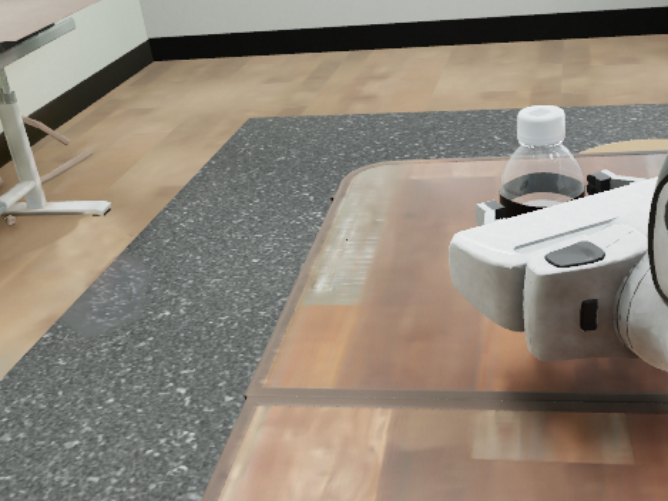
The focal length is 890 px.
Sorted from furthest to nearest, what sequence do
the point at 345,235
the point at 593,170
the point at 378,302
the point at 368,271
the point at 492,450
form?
the point at 593,170 → the point at 345,235 → the point at 368,271 → the point at 378,302 → the point at 492,450

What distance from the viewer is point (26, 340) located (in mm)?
2150

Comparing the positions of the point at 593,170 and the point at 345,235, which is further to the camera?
the point at 593,170

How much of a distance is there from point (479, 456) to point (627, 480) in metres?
0.088

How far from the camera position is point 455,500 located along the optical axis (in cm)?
51.8

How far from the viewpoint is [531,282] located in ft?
1.670

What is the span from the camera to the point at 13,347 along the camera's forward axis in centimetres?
212.7

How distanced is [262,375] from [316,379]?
0.042m

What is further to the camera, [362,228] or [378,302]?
[362,228]

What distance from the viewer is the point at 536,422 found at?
1.878 ft

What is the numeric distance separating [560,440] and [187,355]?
150.7 centimetres

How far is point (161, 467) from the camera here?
5.399ft

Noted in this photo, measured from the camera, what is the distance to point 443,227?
843 mm

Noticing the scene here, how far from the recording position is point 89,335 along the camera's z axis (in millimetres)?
2114

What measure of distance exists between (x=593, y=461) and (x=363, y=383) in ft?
0.563

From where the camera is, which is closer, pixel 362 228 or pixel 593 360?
pixel 593 360

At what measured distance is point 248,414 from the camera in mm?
616

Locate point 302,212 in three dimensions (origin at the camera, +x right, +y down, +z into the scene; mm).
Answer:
(-91, -109, 2595)

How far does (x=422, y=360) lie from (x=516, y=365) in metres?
0.068

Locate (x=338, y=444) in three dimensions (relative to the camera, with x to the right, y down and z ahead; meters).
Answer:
(0.003, 0.126, 0.577)

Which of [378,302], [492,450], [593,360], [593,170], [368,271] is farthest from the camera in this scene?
[593,170]

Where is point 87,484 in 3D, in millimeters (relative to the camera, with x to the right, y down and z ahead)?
(-451, 429, 1628)

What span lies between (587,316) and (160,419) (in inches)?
54.91
